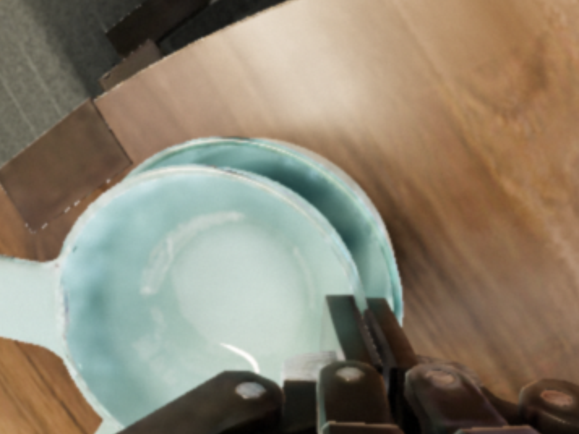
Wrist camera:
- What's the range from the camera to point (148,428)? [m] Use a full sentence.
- From the viewpoint of this photo, point (148,428) is 0.101 metres away.
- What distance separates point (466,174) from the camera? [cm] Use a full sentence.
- Point (466,174) has a depth from the camera of 22.1 centimetres.
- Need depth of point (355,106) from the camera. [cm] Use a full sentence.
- From the viewpoint of this photo, point (355,106) is 22.4 centimetres away.
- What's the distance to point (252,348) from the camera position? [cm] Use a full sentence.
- The camera is separated from point (252,348) by 20.0 centimetres.
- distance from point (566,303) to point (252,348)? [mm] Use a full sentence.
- A straight line from point (566,303) to point (252,348) would be 103 millimetres long.
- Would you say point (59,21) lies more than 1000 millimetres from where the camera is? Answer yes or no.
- Yes.
